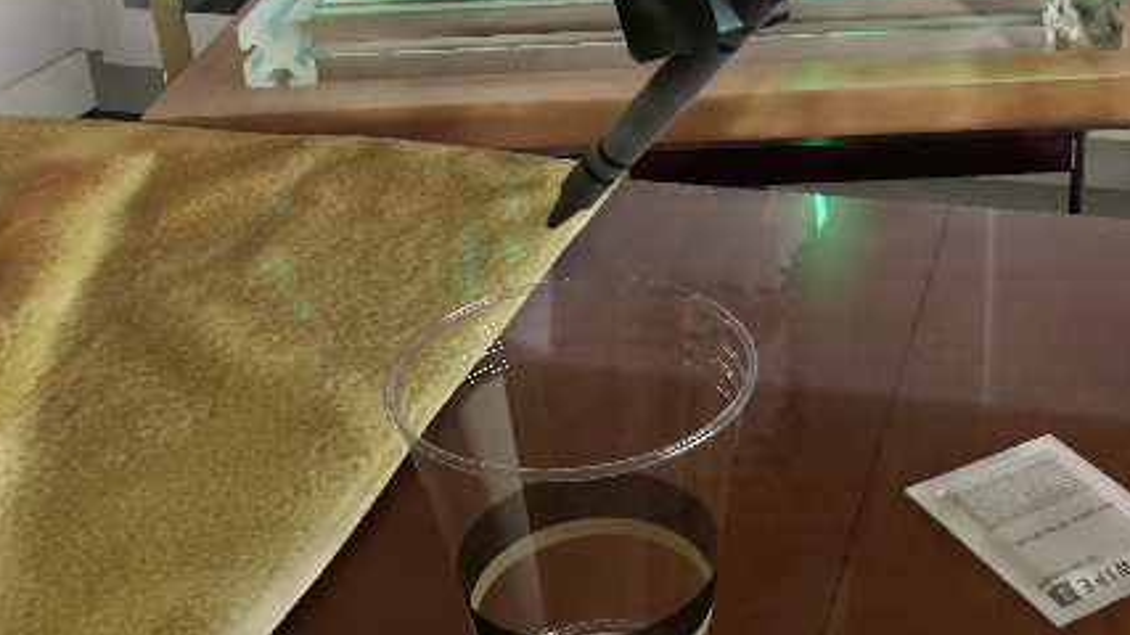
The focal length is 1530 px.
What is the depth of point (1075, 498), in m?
0.512
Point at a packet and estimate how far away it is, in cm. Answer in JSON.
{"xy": [1020, 514], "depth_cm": 50.5}
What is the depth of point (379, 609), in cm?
47.6
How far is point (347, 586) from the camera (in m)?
0.487
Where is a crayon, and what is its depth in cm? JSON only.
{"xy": [657, 96], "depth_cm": 26.1}
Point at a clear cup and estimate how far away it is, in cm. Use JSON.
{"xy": [570, 424], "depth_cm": 44.9}
